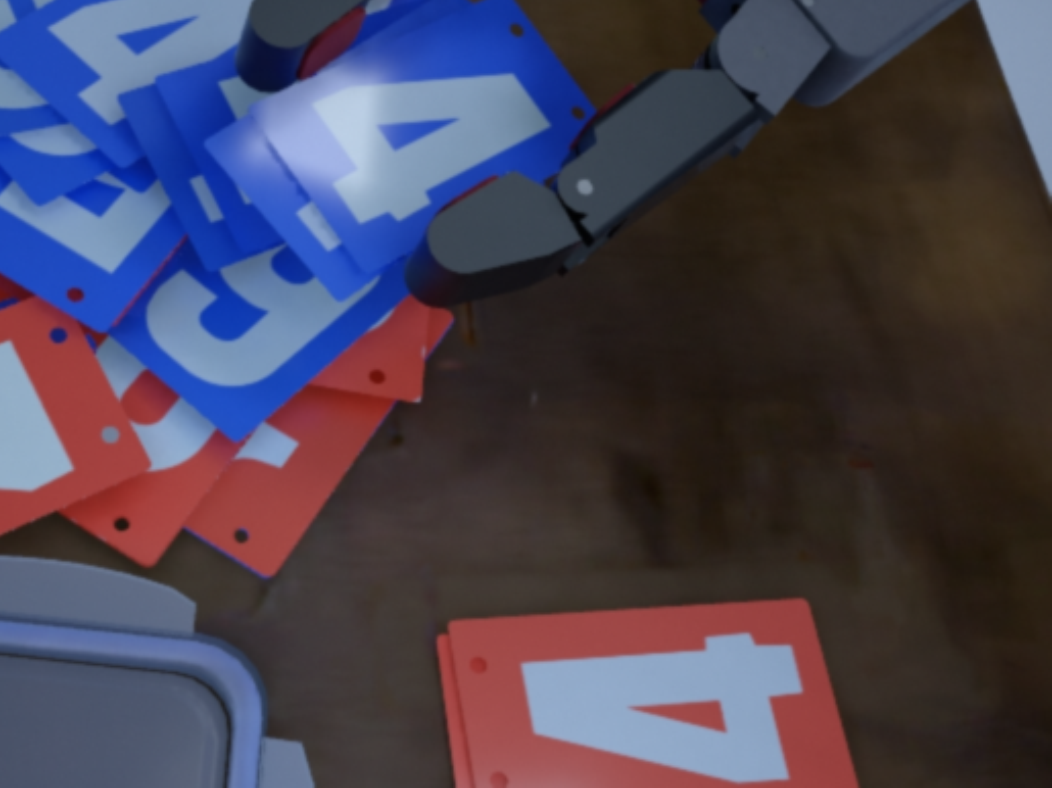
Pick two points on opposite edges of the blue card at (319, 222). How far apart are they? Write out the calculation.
Physical size ≈ 7.9 cm
Endpoints: (225, 127), (375, 278)
Apparent size = √((375 - 225)² + (278 - 127)²) = 213 px
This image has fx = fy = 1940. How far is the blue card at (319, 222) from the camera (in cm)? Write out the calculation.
Distance from the camera = focal length × physical size / apparent size = 1940 × 7.9 / 213 = 72.0 cm
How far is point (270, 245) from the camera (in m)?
0.752
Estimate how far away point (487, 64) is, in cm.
78.0
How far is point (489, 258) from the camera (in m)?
0.694
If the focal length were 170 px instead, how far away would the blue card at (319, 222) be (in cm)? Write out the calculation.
Distance from the camera = focal length × physical size / apparent size = 170 × 7.9 / 213 = 6.3 cm
